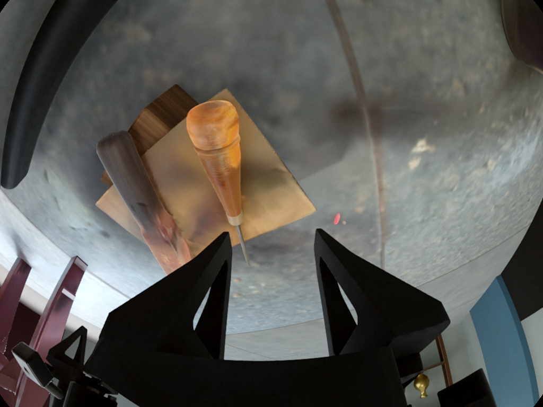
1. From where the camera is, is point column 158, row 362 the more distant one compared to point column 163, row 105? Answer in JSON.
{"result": false}
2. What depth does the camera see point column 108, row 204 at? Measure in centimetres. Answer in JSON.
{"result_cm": 23.2}
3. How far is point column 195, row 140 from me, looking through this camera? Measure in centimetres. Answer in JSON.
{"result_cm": 14.7}
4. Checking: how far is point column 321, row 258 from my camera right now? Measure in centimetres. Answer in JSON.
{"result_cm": 10.6}
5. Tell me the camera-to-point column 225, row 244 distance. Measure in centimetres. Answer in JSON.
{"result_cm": 10.3}
